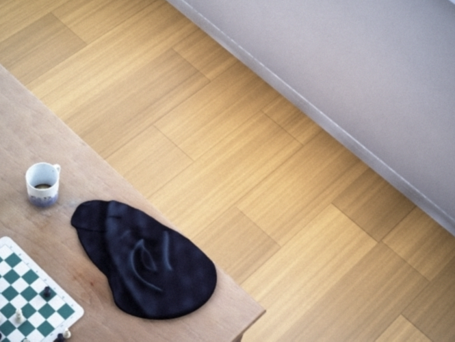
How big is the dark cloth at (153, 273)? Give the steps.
Physical size: about 47.8 cm
Endpoints: (71, 225), (204, 303)
Size in the image = sqrt((204 - 71)^2 + (303 - 225)^2) = 154 px
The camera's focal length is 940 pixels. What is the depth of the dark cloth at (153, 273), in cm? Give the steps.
Depth = focal length * physical size / size in the image = 940 * 47.8 / 154 = 291.8 cm
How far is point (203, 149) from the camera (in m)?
4.05
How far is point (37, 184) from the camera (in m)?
2.97
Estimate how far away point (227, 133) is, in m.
4.12
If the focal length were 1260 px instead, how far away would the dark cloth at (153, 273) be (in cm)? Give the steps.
Depth = focal length * physical size / size in the image = 1260 * 47.8 / 154 = 391.1 cm
